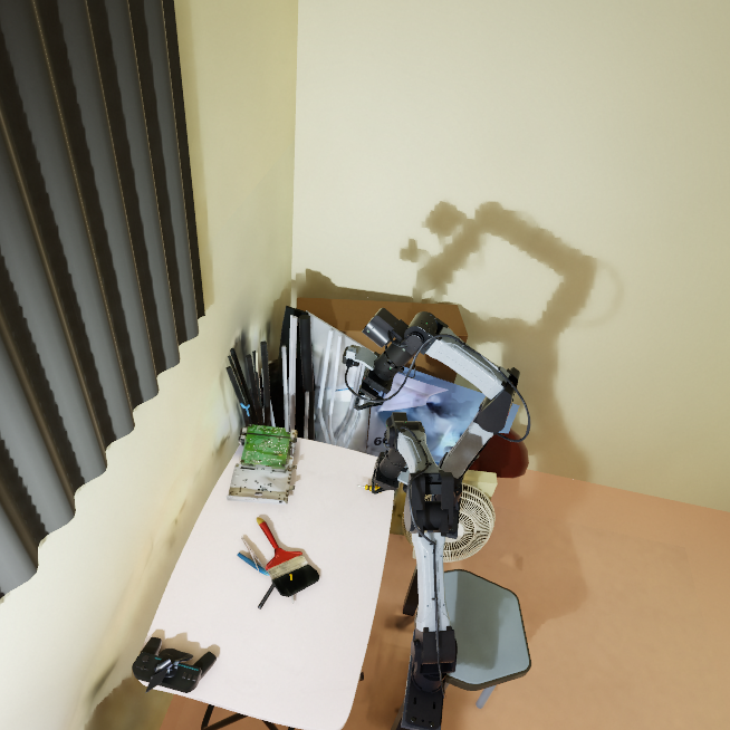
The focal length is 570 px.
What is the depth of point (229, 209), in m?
1.351
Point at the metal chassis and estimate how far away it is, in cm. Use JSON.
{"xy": [277, 486], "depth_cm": 153.9}
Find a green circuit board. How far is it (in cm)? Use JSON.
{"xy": [259, 448], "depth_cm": 159.6}
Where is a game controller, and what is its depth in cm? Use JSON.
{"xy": [162, 670], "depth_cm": 114.5}
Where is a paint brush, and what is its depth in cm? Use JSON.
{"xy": [299, 568], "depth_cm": 138.8}
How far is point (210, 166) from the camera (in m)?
1.194
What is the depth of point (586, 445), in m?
2.400
